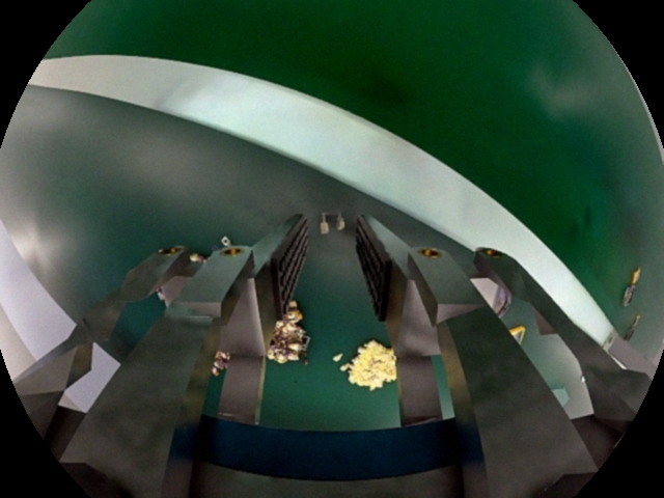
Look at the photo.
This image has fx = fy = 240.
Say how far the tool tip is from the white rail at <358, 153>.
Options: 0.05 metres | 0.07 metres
0.05 metres
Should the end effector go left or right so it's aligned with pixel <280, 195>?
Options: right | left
left
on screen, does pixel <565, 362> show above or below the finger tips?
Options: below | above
below
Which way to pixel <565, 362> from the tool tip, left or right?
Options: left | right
right
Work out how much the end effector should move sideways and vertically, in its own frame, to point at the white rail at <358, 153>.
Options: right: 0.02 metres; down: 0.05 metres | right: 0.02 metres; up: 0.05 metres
right: 0.02 metres; up: 0.05 metres
